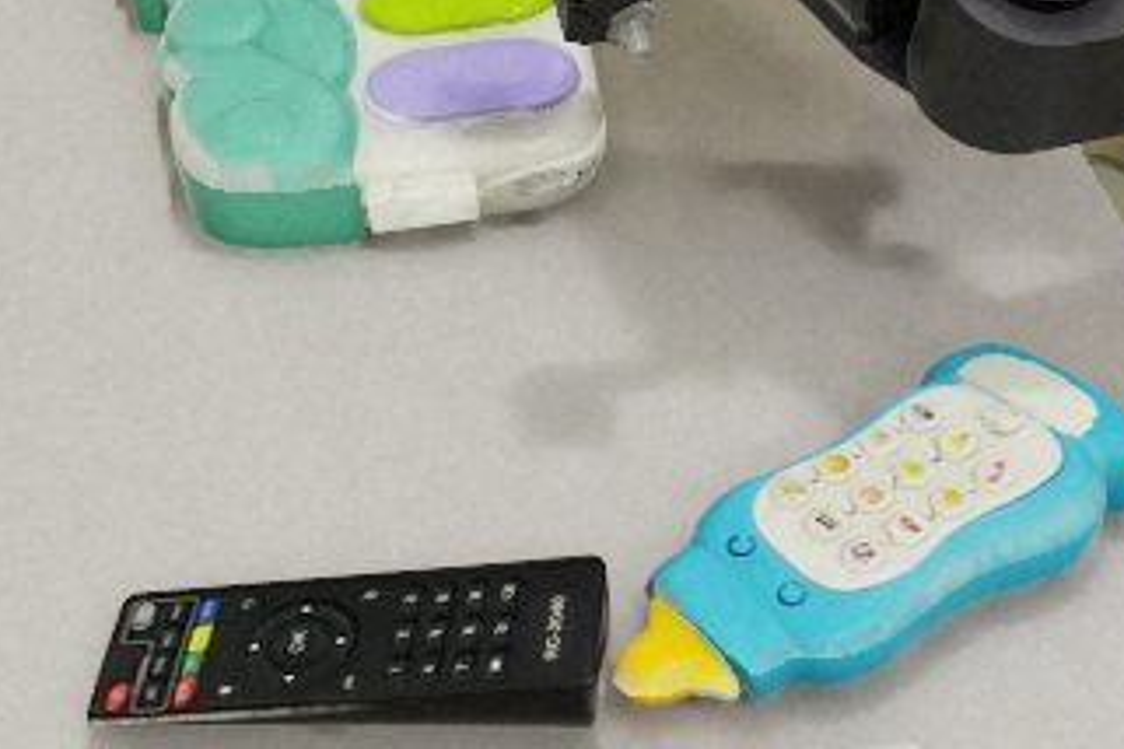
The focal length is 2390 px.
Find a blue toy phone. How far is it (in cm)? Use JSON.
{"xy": [814, 582], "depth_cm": 64.4}
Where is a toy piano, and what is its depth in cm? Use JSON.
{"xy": [285, 57], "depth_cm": 87.7}
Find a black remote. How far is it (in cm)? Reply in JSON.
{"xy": [173, 645], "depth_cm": 67.4}
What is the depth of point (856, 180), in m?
0.835
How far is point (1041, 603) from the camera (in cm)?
66.6
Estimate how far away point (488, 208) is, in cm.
83.3
